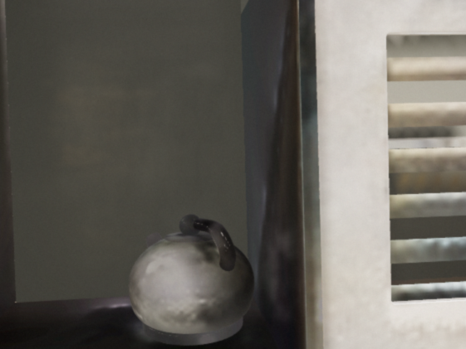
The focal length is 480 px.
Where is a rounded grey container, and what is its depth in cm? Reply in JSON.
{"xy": [168, 285], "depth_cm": 42.7}
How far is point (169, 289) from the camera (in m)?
0.43
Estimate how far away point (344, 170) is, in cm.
33.8
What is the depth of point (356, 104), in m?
0.34
